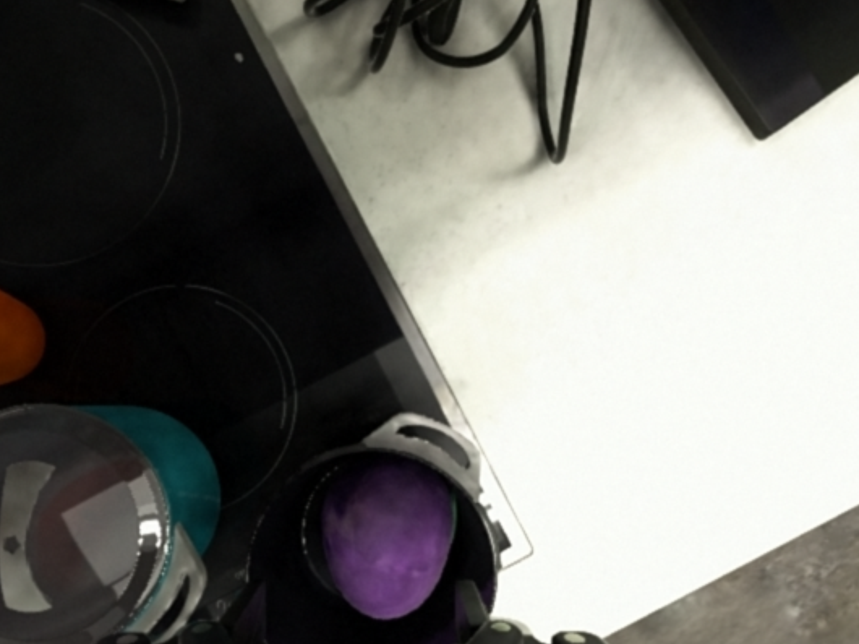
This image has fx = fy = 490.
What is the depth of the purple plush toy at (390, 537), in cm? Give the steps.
Real size ≈ 6.8 cm
Opposite edges: (321, 514), (446, 556)
Size in pixels = √((446 − 321)² + (556 − 514)²) = 132 px
Distance from the camera = focal length × real size ÷ size in pixels = 490 × 6.8 ÷ 132 = 25.2 cm
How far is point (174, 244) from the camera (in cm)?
30.0
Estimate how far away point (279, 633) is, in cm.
23.1
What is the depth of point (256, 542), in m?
0.225
